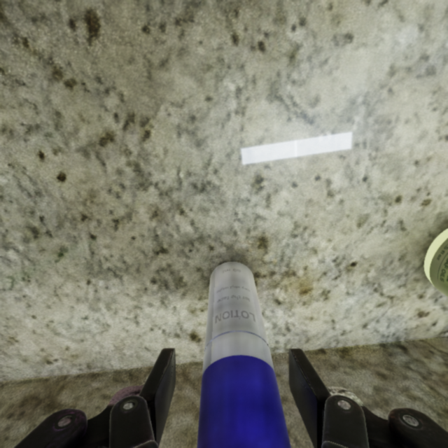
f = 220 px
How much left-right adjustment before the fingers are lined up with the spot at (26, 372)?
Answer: Left: 21.0 cm.
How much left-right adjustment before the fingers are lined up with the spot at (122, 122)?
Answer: Left: 6.9 cm.
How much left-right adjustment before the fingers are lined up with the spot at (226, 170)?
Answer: Left: 0.3 cm.
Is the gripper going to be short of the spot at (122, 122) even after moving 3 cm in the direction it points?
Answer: No.
